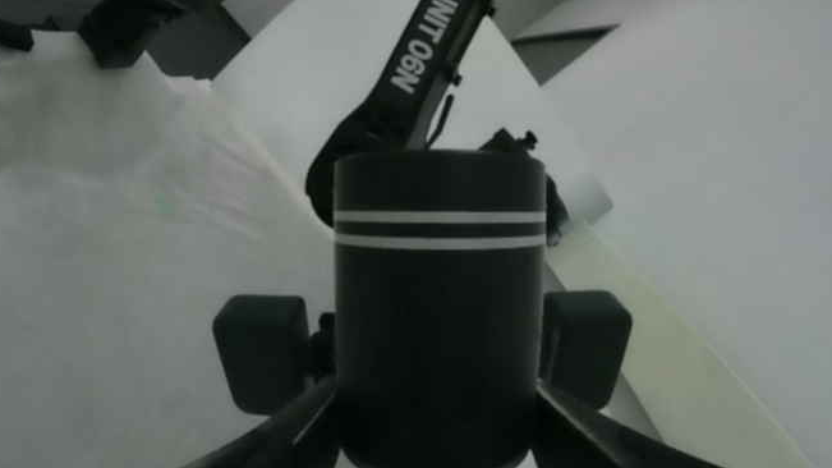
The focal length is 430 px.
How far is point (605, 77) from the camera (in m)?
1.554
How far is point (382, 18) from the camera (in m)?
0.745
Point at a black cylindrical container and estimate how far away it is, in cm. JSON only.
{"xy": [455, 393], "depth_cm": 8.0}
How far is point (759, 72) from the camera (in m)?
0.814
